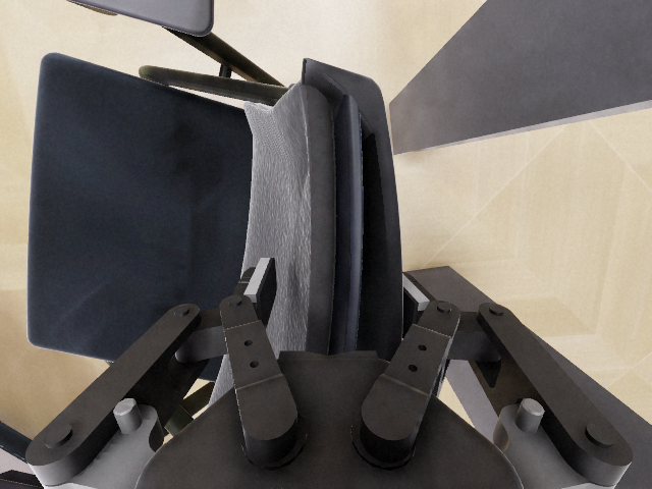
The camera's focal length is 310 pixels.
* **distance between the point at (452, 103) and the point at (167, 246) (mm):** 476
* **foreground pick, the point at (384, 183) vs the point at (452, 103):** point at (384, 183)
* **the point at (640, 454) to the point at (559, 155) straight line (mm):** 815
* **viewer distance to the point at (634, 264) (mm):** 968
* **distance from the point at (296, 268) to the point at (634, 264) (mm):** 1278
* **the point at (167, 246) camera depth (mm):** 461
